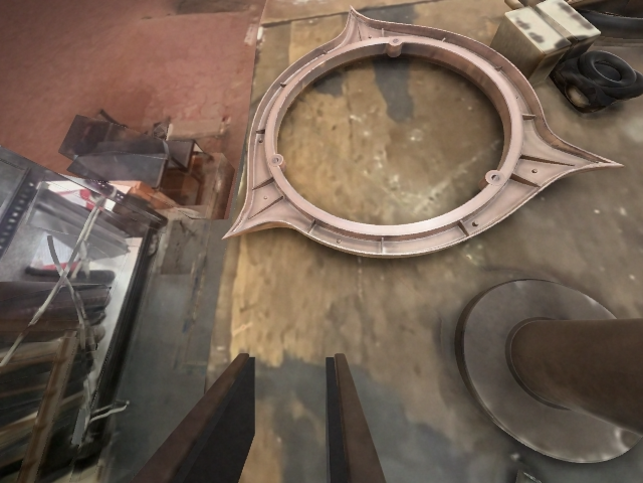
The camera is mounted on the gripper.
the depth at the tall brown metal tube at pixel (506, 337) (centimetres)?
14.5 centimetres.

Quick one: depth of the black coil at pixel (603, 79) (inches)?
7.4 inches.

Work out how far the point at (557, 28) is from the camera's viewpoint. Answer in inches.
7.9 inches.

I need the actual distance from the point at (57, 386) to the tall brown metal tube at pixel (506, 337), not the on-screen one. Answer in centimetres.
120.5 centimetres.

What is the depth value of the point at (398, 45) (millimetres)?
232 millimetres.

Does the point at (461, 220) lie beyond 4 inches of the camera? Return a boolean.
True

